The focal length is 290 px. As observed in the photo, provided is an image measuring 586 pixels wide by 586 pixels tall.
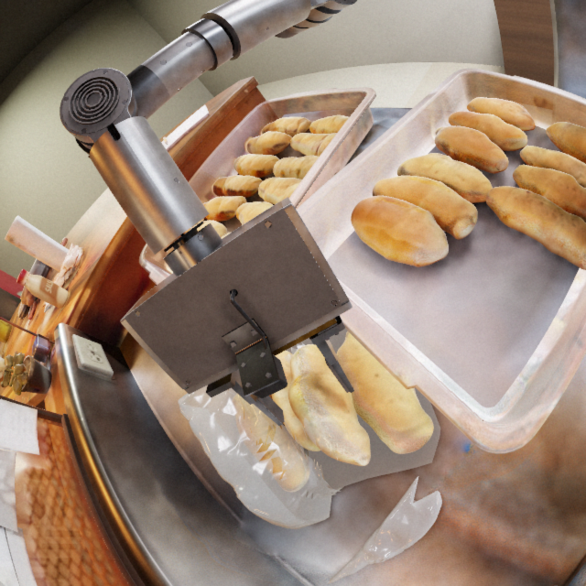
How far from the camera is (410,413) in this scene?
24.3cm

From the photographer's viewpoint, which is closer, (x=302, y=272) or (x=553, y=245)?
(x=302, y=272)

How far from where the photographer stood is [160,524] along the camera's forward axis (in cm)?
22.3

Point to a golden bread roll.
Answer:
[438, 200]

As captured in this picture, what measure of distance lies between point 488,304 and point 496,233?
99 millimetres

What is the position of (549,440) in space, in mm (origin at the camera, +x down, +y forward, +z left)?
(147, 182, -255)

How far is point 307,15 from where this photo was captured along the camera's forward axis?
0.689 ft

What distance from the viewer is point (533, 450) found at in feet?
0.616

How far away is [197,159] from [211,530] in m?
0.706

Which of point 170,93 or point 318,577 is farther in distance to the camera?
point 318,577

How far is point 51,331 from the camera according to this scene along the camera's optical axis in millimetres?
548

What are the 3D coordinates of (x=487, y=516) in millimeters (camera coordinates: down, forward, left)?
(221, 180, -192)

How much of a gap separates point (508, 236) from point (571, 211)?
3.81 inches

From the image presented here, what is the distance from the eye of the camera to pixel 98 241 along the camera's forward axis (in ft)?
1.934

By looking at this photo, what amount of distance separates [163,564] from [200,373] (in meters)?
0.205

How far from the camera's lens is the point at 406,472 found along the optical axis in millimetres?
245

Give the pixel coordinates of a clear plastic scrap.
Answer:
(422, 511)

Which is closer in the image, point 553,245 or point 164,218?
point 164,218

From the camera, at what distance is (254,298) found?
19.0cm
